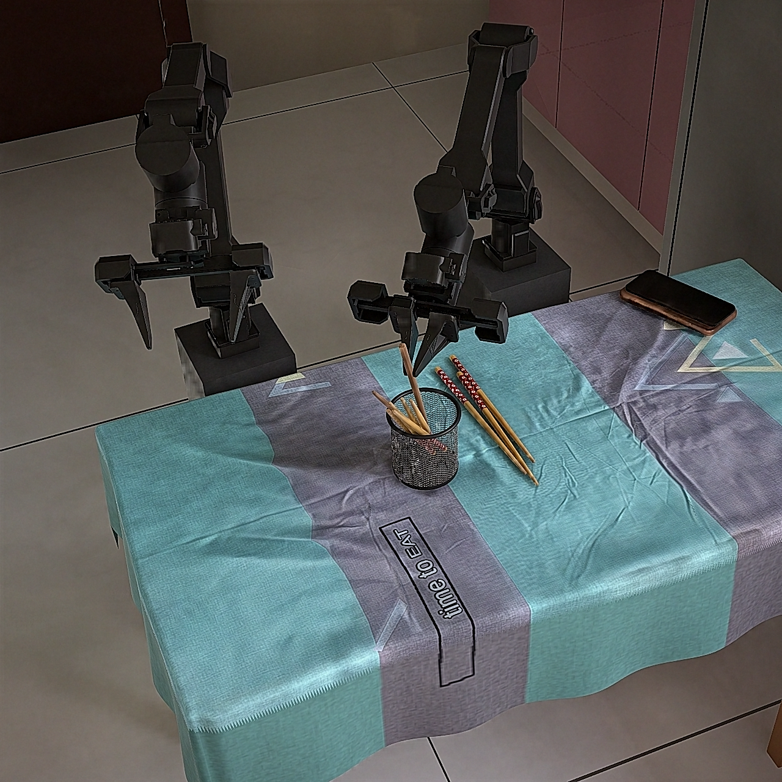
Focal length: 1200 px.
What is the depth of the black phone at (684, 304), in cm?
181.1
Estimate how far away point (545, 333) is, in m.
1.743
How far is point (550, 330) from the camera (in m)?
1.749
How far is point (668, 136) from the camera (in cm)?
288.7
